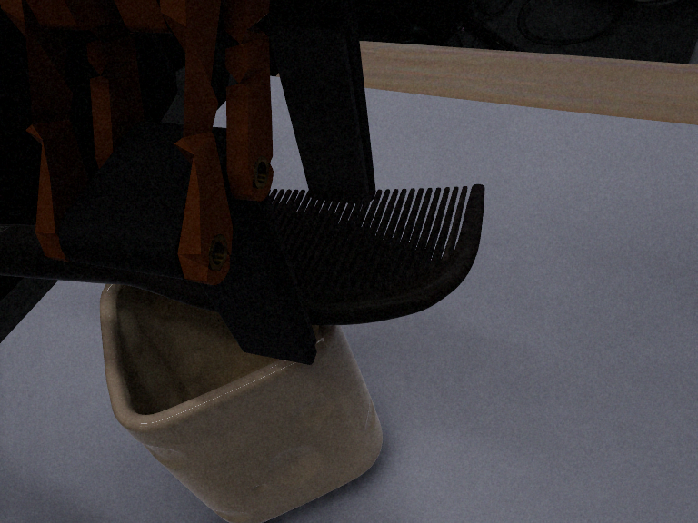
Q: Which of the black comb at <370, 280> and pixel <88, 45> is at the greater distance from the camera?
A: the black comb at <370, 280>
Q: dist pixel <609, 503> to pixel <88, 45>?
A: 25.7 cm
Q: How much farther than pixel <496, 425> is pixel <383, 21> from the camera?
A: 135.3 cm
Q: Pixel <552, 483> closer than 15 cm to the lens? Yes or no?
A: no
Q: Find the distance between pixel <609, 503> and the camera.
A: 25.8 cm
Q: Nearer to camera: pixel <660, 173>, or pixel <553, 466>?
A: pixel <553, 466>
Q: How far is pixel <553, 466> away from the black comb at <370, 280>?
A: 16.2 cm
Q: Determine the distance from pixel <383, 21> to pixel <660, 173>.
A: 140.5 cm
